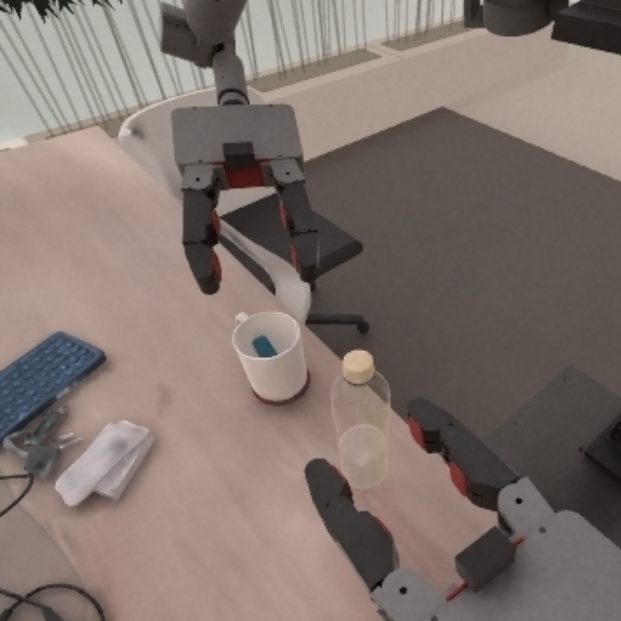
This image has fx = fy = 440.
Could you estimate how much farther the spot at (531, 421) is from the camera than the spot at (257, 131), in centimeters?
Answer:
18.8cm
Is the clear bottle seen at (367, 450) in excess of 30cm from the lens? Yes or no?
Answer:
Yes
Range to the spot at (204, 154), in centimeters?
Answer:
71.4cm
